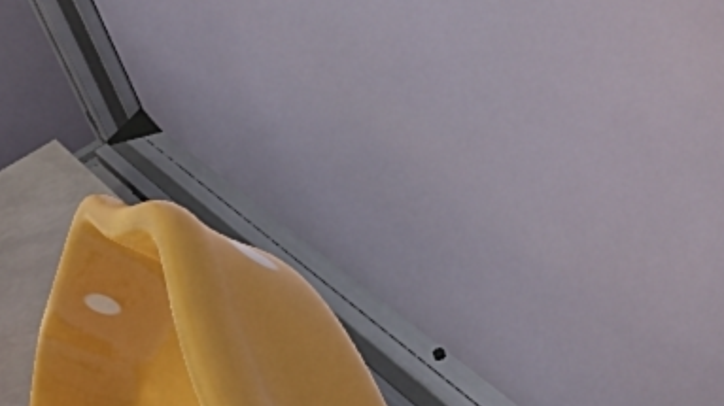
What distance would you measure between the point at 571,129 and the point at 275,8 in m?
0.20

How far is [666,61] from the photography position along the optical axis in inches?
14.55

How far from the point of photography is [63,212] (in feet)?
2.51

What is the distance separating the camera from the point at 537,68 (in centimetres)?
43.1

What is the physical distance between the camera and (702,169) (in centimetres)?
38.4

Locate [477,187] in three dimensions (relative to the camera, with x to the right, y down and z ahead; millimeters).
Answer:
(43, -6, 522)

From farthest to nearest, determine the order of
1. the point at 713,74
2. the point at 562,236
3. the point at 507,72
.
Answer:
the point at 562,236 → the point at 507,72 → the point at 713,74

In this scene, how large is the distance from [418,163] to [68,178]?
302mm

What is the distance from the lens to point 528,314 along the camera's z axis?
548 millimetres

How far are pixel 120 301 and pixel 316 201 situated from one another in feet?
1.57

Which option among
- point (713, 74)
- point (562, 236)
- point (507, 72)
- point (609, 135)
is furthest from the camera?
point (562, 236)

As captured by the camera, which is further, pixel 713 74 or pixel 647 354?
pixel 647 354

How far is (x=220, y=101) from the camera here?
74.8 cm

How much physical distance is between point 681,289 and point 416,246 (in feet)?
0.65

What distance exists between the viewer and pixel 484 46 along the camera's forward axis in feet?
1.49

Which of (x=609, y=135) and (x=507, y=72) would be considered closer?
(x=609, y=135)

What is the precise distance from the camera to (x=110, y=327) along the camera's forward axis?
0.23 m

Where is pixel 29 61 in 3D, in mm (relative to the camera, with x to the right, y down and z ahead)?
(-213, -91, 888)

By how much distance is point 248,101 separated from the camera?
70.5cm

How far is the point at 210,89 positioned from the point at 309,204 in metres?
0.09

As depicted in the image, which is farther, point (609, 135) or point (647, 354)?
point (647, 354)

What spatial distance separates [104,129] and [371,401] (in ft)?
2.55

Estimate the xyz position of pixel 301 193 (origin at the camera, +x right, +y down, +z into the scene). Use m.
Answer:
(-0.031, -0.005, 0.716)
